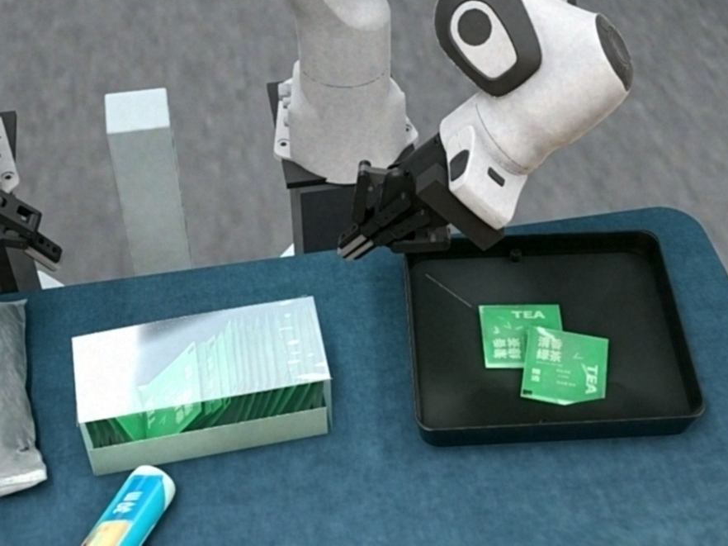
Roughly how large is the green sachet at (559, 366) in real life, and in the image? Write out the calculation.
True size ≈ 8.8 cm
Edges: (525, 362), (605, 372)
Apparent size = √((605 − 525)² + (372 − 362)²) = 81 px
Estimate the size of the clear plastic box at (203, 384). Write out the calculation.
True size ≈ 24.1 cm
Edges: (76, 408), (326, 362)
Apparent size = √((326 − 76)² + (408 − 362)²) = 254 px
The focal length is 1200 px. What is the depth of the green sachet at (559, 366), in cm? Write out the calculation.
Distance from the camera = focal length × true size / apparent size = 1200 × 8.8 / 81 = 130.4 cm
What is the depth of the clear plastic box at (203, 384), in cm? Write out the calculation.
Distance from the camera = focal length × true size / apparent size = 1200 × 24.1 / 254 = 113.9 cm
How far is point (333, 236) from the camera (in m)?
1.565
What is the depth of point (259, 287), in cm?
138.2
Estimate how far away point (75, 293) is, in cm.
136.8
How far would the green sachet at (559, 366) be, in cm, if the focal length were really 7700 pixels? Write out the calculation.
Distance from the camera = focal length × true size / apparent size = 7700 × 8.8 / 81 = 836.5 cm
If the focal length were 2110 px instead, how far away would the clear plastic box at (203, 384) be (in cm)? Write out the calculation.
Distance from the camera = focal length × true size / apparent size = 2110 × 24.1 / 254 = 200.2 cm
